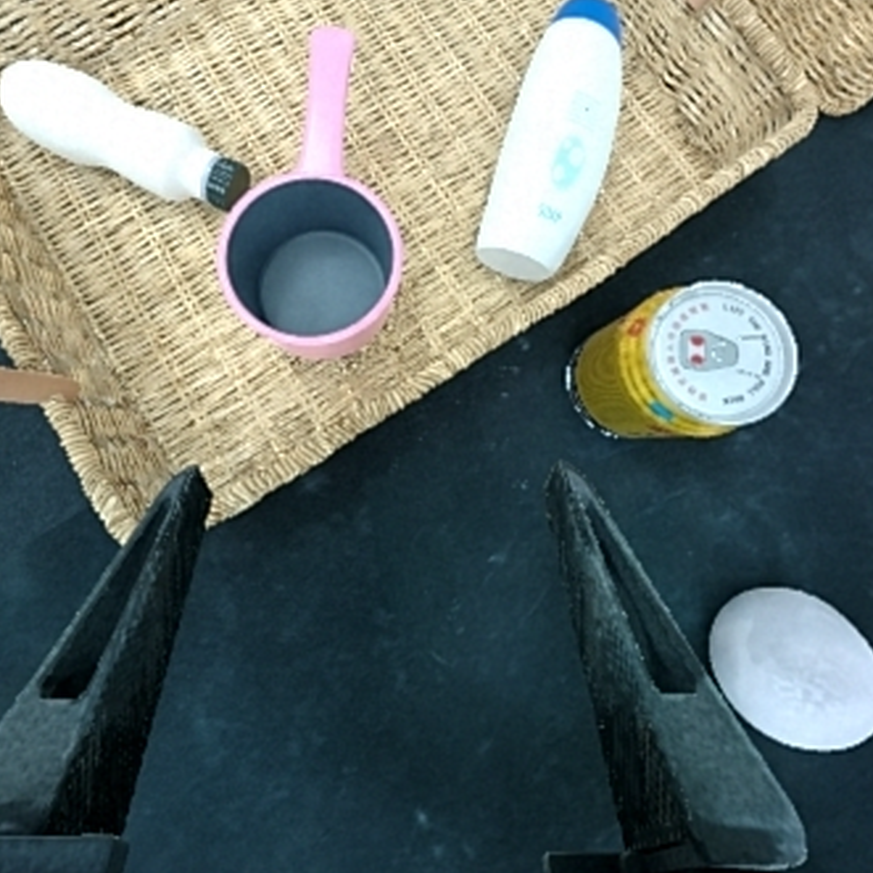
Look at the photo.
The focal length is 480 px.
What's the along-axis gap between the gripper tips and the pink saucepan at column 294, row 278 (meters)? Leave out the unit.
0.162
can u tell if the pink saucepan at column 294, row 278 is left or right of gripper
left
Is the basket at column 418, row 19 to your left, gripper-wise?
no
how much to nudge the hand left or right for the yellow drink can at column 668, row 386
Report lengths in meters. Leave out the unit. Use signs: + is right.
0.113
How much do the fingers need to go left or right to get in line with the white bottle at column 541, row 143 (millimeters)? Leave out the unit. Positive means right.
80
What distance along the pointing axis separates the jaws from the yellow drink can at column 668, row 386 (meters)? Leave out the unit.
0.063
